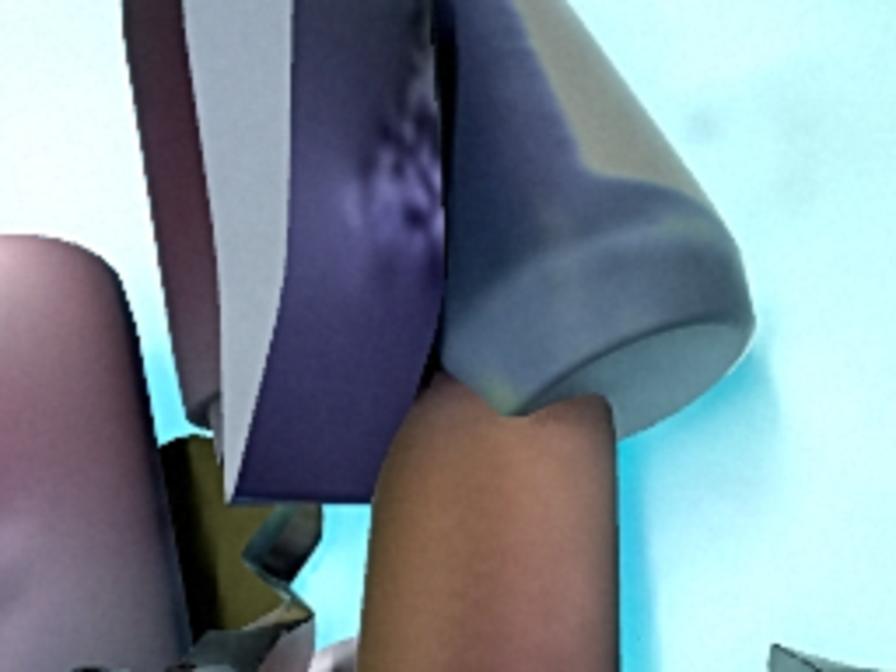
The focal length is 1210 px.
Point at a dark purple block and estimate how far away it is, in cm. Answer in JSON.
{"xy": [344, 99], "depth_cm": 20.1}
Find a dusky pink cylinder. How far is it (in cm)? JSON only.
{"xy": [5, 327], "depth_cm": 23.3}
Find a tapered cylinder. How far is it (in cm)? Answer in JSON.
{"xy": [523, 96], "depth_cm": 21.5}
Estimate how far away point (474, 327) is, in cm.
20.9
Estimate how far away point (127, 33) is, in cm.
26.9
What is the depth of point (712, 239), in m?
0.21
